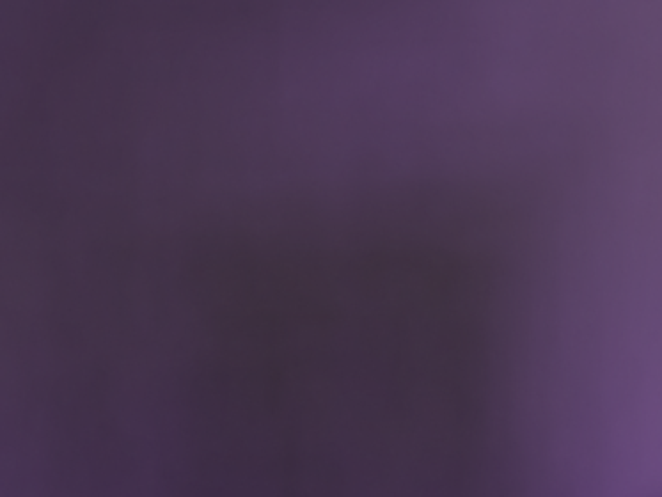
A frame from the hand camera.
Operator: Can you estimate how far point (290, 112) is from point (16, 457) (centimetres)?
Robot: 5.8 cm
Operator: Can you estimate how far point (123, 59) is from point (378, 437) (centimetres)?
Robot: 6.2 cm
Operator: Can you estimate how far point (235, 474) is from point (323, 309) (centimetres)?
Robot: 2.5 cm
